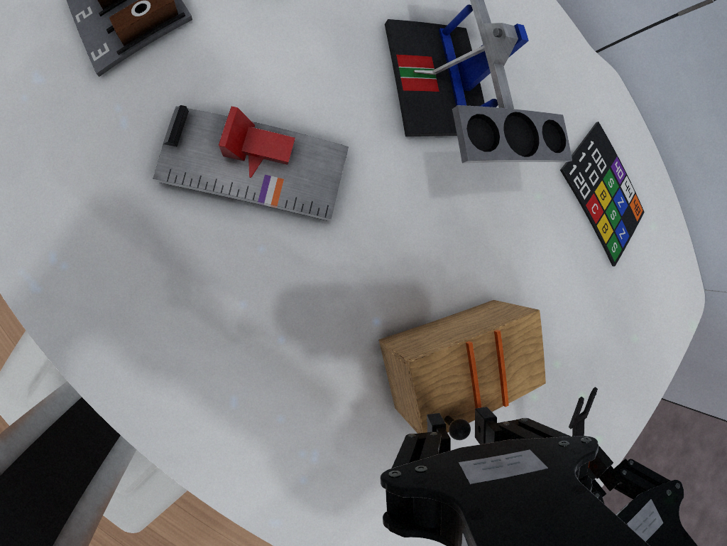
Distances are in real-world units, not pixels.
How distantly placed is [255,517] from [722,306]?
689 mm

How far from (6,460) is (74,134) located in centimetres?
37.3

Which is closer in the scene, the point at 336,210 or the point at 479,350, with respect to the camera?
the point at 479,350

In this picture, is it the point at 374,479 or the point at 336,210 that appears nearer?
the point at 336,210

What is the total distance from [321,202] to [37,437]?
1.564 ft

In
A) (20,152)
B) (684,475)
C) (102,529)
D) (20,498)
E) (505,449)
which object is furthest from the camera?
(102,529)

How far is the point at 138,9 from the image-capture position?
0.166 meters

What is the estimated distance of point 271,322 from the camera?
0.228 metres

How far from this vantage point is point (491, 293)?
27.2 cm

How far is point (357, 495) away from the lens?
0.253 meters

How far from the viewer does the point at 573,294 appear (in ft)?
0.982

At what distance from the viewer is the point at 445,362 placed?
203mm

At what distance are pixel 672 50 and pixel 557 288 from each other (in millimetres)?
300

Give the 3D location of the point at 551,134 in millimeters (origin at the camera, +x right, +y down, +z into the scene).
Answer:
(122, -90, 203)

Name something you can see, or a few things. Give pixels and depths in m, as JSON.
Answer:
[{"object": "case", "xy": [474, 371], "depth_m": 0.205}, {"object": "balance", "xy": [454, 89], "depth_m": 0.241}, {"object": "chart", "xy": [606, 193], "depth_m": 0.301}]

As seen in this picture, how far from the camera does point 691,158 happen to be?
30.2 centimetres

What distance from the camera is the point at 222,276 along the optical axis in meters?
0.218

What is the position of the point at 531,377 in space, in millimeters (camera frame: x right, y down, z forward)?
(114, 71, 223)
